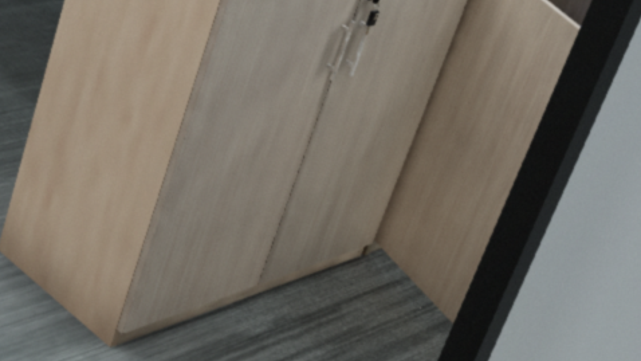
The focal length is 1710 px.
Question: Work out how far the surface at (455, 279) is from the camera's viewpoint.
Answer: The depth is 13.5 ft.

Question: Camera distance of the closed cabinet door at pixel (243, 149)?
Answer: Roughly 11.9 ft.

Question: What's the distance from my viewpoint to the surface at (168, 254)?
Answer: Close to 11.9 ft.

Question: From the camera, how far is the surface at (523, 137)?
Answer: I'd say 12.8 ft.

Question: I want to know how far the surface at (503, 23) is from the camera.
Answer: About 12.9 ft from the camera.

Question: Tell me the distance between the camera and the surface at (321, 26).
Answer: That's 11.8 ft.

